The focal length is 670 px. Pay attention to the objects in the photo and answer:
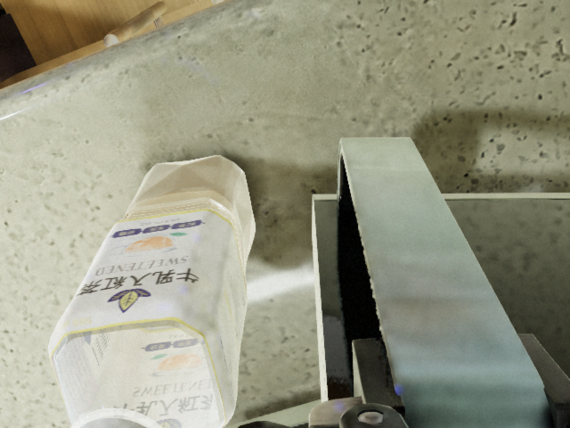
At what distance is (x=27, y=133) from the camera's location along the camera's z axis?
1.195 feet

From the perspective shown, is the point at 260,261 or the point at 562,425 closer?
the point at 562,425

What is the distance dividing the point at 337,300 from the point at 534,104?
0.185 meters

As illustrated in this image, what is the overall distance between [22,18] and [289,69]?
98.5cm

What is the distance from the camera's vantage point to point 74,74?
1.164ft

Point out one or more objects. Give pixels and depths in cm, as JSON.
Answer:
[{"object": "small bottle", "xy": [150, 372], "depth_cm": 20.9}]

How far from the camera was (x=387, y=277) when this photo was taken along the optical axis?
17.7 cm

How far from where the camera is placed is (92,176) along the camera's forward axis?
0.374m

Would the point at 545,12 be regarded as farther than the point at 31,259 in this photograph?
No

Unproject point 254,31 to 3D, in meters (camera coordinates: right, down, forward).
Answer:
(-0.016, -0.093, 0.341)

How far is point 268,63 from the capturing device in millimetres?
348

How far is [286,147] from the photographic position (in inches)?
14.41

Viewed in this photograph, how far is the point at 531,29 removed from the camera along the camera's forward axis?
1.113ft

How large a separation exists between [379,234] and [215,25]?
18.5 cm

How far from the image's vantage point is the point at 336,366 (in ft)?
0.670

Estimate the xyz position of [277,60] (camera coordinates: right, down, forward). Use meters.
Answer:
(-0.004, -0.080, 0.347)

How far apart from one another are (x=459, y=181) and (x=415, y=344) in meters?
0.238

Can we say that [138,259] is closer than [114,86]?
Yes
